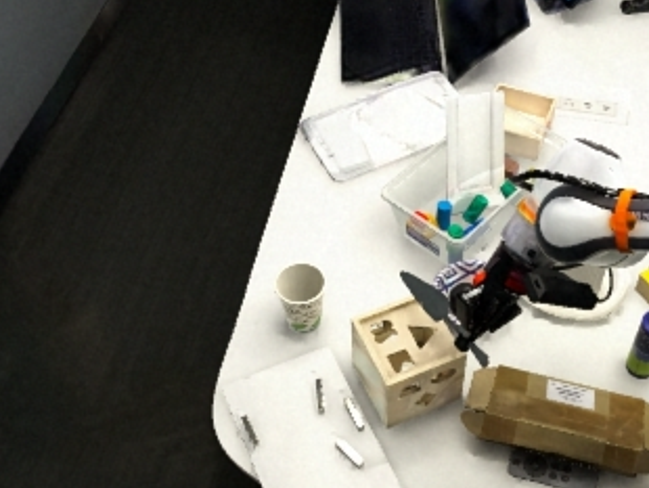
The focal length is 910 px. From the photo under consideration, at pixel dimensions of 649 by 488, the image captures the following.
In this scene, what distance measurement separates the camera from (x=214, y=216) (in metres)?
2.859

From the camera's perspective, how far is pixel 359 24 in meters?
2.159

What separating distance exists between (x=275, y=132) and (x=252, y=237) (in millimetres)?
455

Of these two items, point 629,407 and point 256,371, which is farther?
point 256,371

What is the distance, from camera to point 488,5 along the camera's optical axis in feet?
6.681

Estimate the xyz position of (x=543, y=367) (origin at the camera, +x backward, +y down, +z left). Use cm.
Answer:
(-156.5, 21.5, -38.1)

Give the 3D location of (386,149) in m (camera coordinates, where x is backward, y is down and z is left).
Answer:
(-1.908, -0.196, -0.130)

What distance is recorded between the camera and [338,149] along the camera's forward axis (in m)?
1.915

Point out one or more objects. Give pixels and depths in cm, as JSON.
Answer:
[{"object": "white plastic bin lid", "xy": [363, 135], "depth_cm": 193.5}, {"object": "laptop", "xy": [379, 45], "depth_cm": 211.1}]

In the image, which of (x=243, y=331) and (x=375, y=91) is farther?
(x=375, y=91)

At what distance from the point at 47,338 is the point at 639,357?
1.716 metres

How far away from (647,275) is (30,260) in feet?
6.148

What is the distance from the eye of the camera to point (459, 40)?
2.062 m

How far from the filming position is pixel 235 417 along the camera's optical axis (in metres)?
1.531

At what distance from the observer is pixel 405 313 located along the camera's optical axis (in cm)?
149.6

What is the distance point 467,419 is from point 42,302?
1.630 metres

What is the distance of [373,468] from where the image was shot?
1459 millimetres

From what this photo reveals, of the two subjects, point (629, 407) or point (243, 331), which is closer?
point (629, 407)
